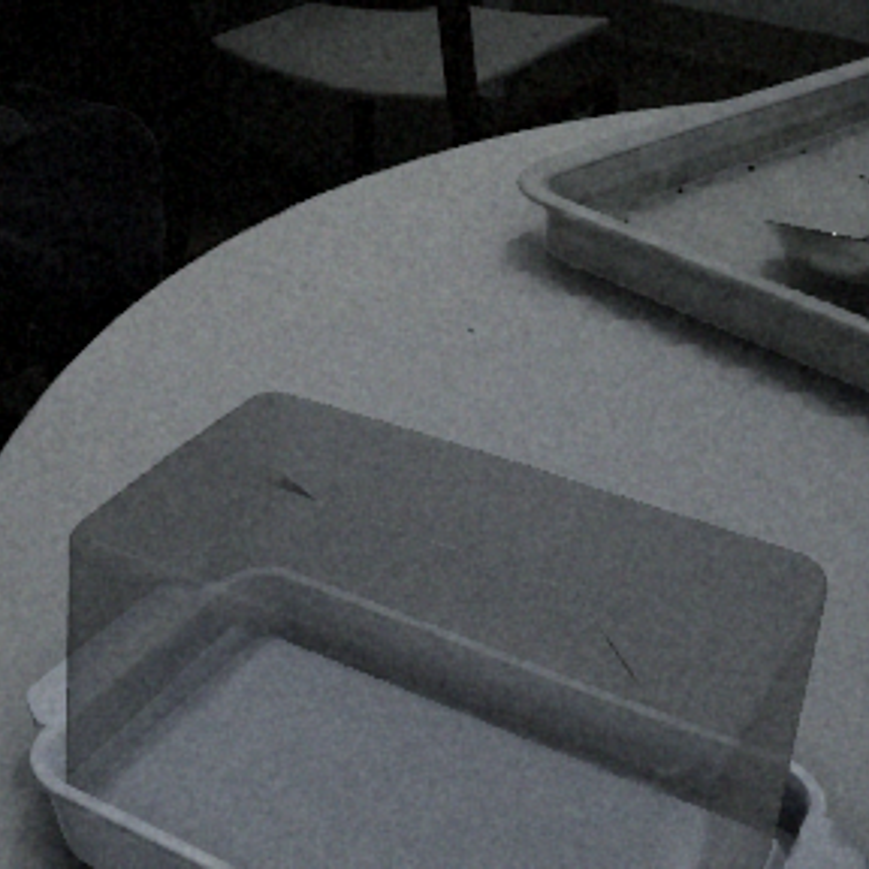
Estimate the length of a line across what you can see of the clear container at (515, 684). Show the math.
Actual size: about 14.2 cm
Opposite edges: (69, 588), (793, 745)
Apparent size = sqrt((793 - 69)^2 + (745 - 588)^2) = 741 px
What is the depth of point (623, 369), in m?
0.537
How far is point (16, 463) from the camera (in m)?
0.473
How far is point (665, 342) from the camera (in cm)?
55.6
